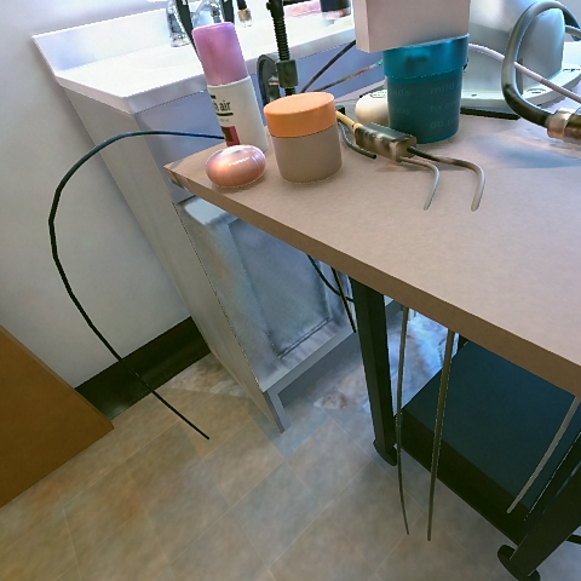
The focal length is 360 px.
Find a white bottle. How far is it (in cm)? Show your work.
Position in the image: (235, 126)
Edge pixels: (219, 123), (260, 112)
Size in pixels = √((260 - 219)² + (123 - 112)²) = 42 px
True size ≈ 4.0 cm
Depth = focal length · true size / size in pixels = 360 · 4.0 / 42 = 34.3 cm
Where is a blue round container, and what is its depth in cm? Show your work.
Position in the image: (441, 101)
Edge pixels: (387, 111), (460, 103)
Size in pixels = √((460 - 387)² + (111 - 103)²) = 73 px
True size ≈ 6.2 cm
Depth = focal length · true size / size in pixels = 360 · 6.2 / 73 = 30.6 cm
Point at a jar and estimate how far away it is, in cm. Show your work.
Position in the image: (312, 165)
Edge pixels: (277, 161), (341, 149)
Size in pixels = √((341 - 277)² + (161 - 149)²) = 65 px
True size ≈ 5.2 cm
Depth = focal length · true size / size in pixels = 360 · 5.2 / 65 = 28.8 cm
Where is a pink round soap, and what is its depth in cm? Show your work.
Position in the image: (231, 166)
Edge pixels: (206, 166), (266, 166)
Size in pixels = 266 - 206 = 60 px
True size ≈ 5.0 cm
Depth = focal length · true size / size in pixels = 360 · 5.0 / 60 = 30.0 cm
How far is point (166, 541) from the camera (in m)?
0.867
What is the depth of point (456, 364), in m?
0.835
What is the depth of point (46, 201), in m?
0.818
